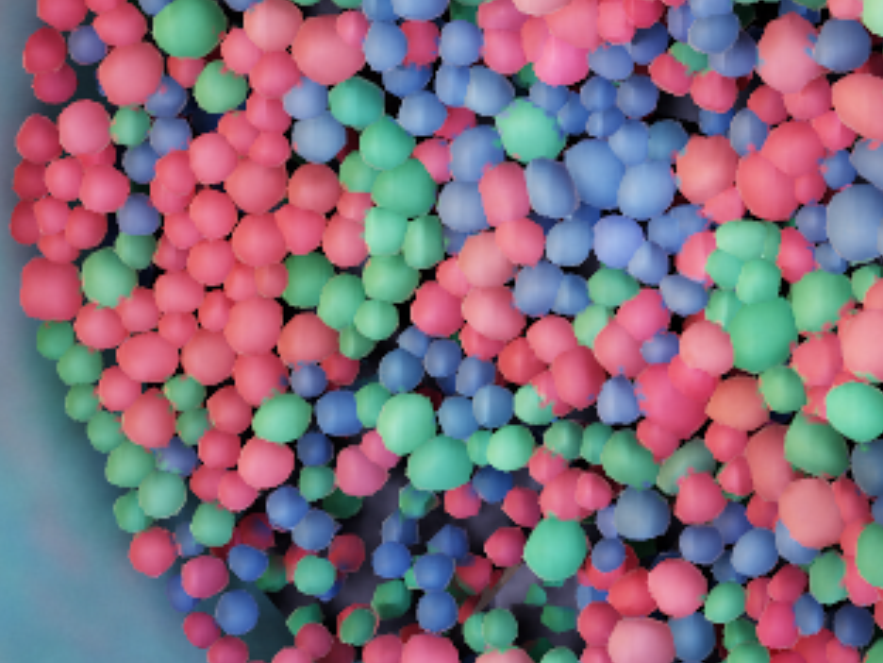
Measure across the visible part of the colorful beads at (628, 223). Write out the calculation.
True size ≈ 3.0 cm
Endpoints: (524, 173), (775, 295)
Apparent size = √((775 - 524)² + (295 - 173)²) = 279 px
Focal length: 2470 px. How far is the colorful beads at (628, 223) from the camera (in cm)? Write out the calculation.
Depth = focal length · true size / apparent size = 2470 · 3.0 / 279 = 26.6 cm
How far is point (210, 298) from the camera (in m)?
0.270
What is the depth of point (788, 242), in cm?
26.3
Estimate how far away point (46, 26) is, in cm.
26.2
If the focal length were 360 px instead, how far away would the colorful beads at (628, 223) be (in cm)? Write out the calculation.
Depth = focal length · true size / apparent size = 360 · 3.0 / 279 = 3.9 cm
